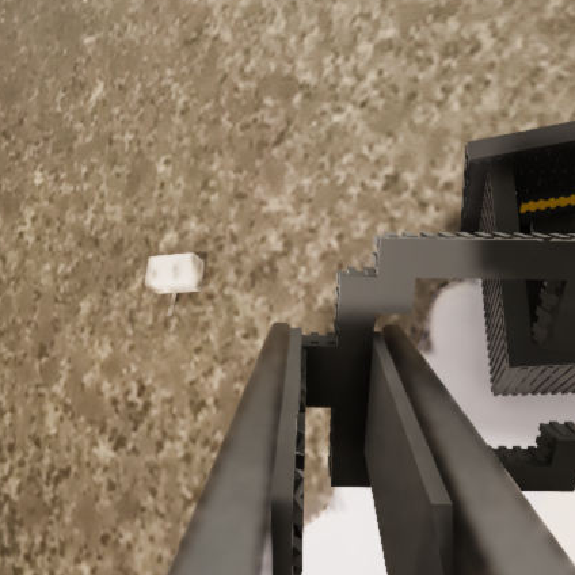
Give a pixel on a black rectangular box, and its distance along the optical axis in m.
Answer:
[574, 311], 0.077 m

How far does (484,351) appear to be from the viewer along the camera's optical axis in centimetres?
16.5

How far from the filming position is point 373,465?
0.238 ft

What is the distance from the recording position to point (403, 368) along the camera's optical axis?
66mm

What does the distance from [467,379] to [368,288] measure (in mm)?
107

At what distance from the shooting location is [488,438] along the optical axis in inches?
5.97

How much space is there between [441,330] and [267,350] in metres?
0.120

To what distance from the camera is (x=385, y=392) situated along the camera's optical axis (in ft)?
0.212

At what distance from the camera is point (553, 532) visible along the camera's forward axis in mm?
133

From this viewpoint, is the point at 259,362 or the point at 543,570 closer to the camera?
the point at 543,570

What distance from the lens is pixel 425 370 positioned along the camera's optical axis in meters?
0.064

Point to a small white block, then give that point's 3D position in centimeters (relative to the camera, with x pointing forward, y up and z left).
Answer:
[167, 270], at (21.7, 0.6, 5.7)

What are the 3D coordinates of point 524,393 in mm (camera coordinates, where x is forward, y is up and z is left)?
(151, -38, -84)

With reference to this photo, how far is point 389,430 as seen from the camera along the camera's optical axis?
6.0cm

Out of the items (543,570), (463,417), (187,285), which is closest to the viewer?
(543,570)

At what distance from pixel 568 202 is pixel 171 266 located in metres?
0.165

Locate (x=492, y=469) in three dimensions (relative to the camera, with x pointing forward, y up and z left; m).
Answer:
(0.041, -0.018, -0.021)

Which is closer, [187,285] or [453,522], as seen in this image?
[453,522]
